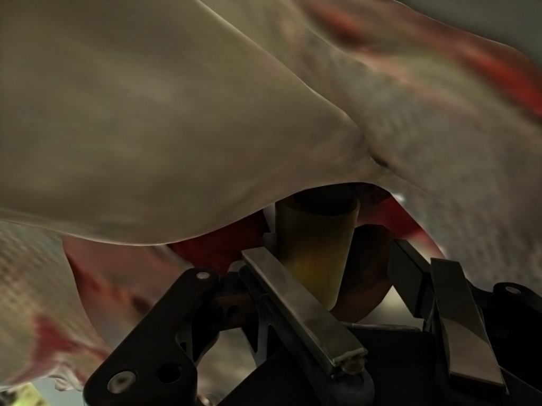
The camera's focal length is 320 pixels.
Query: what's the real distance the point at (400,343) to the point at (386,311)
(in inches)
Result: ~5.2 in
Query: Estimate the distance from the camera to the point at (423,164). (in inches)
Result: ~4.7 in
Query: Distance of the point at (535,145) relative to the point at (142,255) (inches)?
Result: ~9.7 in
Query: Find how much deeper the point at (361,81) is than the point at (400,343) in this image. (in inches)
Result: ~1.1 in
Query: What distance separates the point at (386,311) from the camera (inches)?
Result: ~8.2 in
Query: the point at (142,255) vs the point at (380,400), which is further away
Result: the point at (142,255)
